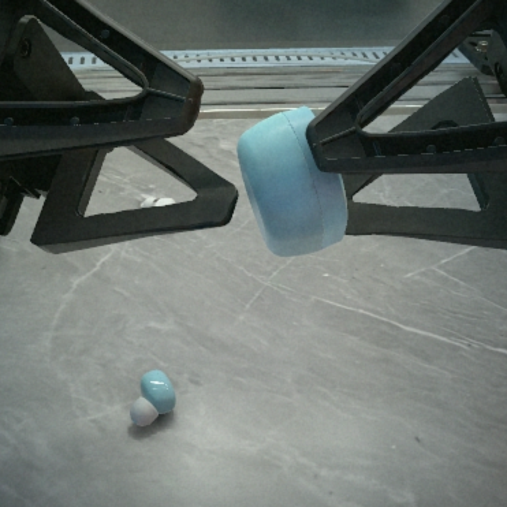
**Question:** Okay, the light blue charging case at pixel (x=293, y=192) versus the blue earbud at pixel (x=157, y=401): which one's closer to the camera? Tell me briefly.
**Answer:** Closer: the light blue charging case

